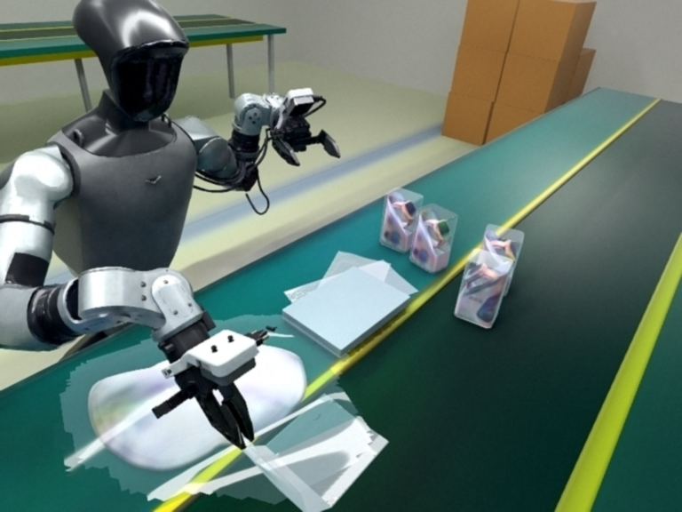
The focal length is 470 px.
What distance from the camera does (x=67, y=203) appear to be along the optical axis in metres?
0.665

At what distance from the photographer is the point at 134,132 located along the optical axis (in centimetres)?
67.9

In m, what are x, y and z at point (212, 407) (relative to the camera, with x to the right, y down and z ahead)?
(-0.134, 0.158, 0.493)

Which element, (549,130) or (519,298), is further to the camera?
(549,130)

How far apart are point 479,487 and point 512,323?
363 millimetres

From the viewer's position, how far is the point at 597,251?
1.143 m

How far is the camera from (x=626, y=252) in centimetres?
114.4

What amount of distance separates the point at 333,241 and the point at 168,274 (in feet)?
2.039

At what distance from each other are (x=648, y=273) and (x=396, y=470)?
0.809m

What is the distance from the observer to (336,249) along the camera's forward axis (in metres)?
1.068

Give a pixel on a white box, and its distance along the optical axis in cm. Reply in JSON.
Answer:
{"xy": [342, 316], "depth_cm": 82.8}

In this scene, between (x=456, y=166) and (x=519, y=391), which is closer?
(x=519, y=391)

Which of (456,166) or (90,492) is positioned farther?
(456,166)

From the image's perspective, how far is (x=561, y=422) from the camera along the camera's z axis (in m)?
0.702

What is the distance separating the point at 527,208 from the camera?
1312 mm

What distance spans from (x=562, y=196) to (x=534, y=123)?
770 millimetres

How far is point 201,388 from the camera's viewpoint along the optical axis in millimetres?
481

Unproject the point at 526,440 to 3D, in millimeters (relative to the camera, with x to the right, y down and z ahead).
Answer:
(263, 262, 671)
